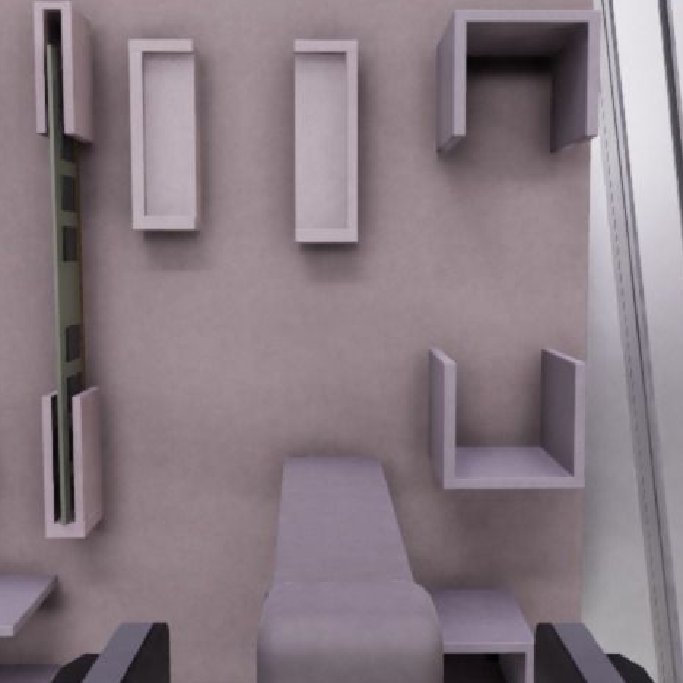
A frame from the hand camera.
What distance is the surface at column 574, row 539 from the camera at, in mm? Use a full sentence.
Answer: The surface at column 574, row 539 appears at a camera distance of 297 millimetres.
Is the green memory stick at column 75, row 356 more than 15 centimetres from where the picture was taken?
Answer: yes
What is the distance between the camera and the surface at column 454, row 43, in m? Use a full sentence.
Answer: The camera is separated from the surface at column 454, row 43 by 0.242 metres.
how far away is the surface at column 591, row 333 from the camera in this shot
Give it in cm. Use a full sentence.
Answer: The camera sees the surface at column 591, row 333 at a depth of 29.8 centimetres.
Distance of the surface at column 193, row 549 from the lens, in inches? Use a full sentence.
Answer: The surface at column 193, row 549 has a depth from the camera of 11.7 inches.
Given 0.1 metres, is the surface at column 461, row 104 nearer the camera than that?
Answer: no
